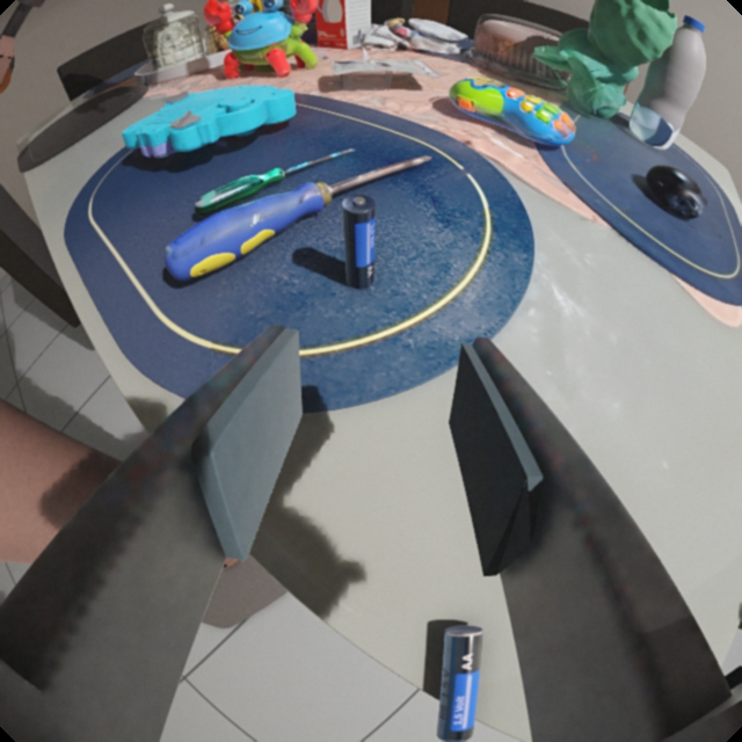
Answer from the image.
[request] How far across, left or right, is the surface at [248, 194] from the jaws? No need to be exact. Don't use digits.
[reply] left by nine centimetres
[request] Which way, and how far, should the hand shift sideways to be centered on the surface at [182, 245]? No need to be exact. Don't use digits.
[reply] left by ten centimetres
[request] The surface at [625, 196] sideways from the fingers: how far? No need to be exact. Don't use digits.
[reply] right by twenty-two centimetres
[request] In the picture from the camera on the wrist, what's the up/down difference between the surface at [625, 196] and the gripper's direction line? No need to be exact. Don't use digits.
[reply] up by eight centimetres
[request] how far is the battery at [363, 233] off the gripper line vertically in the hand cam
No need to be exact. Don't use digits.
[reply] up by three centimetres
